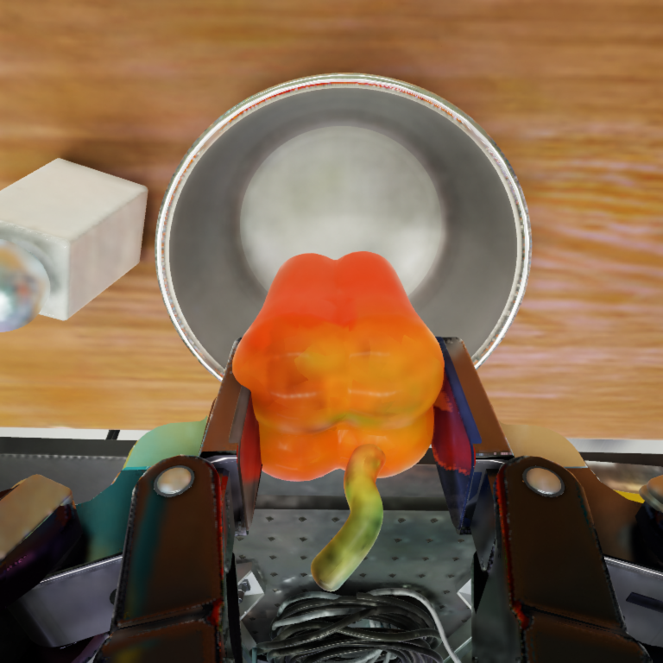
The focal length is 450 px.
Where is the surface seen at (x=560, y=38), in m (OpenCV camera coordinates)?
(0.077, -0.099, 0.150)

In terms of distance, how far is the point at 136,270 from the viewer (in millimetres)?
195

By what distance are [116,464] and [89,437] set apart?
113.7 cm

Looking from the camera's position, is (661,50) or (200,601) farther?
(661,50)

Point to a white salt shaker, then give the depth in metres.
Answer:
[97, 224], 0.143 metres

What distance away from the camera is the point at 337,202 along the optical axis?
177 mm

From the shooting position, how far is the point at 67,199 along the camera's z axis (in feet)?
0.482

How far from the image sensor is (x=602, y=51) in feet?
0.499

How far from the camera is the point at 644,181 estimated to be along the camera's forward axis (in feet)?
0.574

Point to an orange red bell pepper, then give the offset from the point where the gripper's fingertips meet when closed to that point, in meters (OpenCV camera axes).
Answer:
[350, 317], offset (0.000, -0.012, -0.020)

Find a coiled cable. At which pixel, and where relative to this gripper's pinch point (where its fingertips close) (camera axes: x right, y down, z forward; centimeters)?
(407, 590), offset (6.2, 21.6, 27.7)

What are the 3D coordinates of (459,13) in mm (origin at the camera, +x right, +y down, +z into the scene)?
(42, -105, 147)

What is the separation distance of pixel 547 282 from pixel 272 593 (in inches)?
14.11

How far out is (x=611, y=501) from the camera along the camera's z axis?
6.6 centimetres

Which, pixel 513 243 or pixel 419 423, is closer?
pixel 419 423

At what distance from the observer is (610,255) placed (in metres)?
0.191

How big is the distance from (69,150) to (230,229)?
6.6 cm

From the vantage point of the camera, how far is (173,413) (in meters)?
0.239

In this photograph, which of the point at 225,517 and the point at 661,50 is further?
the point at 661,50

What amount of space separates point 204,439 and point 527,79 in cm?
16.2
